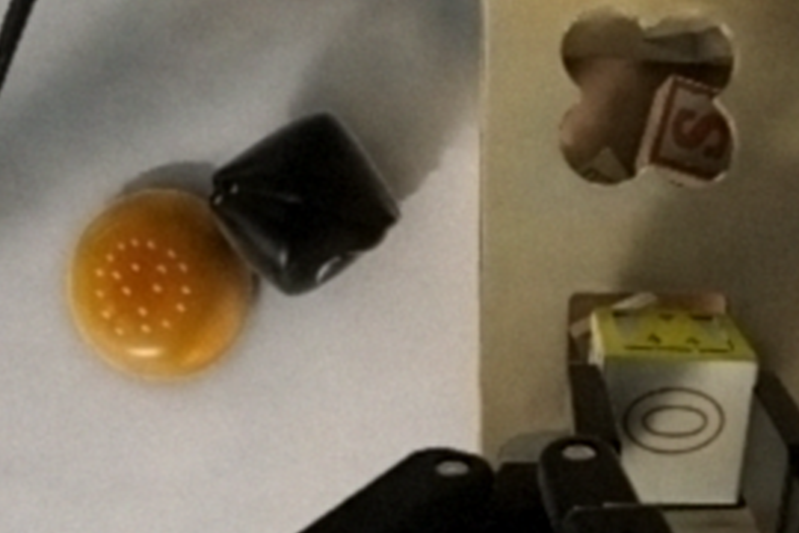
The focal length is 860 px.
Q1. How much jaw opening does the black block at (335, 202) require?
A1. I'd say 5.3 centimeters.

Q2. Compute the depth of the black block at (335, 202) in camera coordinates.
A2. Somewhere near 26.2 centimeters.

